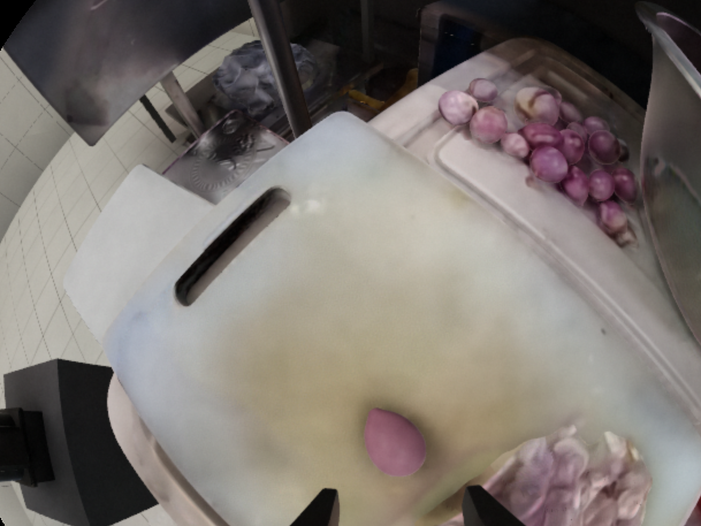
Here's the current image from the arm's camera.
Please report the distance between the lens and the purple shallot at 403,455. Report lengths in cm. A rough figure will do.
Approximately 10 cm
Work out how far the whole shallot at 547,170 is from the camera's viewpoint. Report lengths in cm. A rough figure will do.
Approximately 16 cm
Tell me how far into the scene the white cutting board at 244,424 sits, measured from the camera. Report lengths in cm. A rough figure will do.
Approximately 12 cm
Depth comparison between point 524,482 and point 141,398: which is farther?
Point 141,398
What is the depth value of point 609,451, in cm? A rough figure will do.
Approximately 9 cm
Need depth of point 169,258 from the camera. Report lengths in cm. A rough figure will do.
Approximately 16 cm
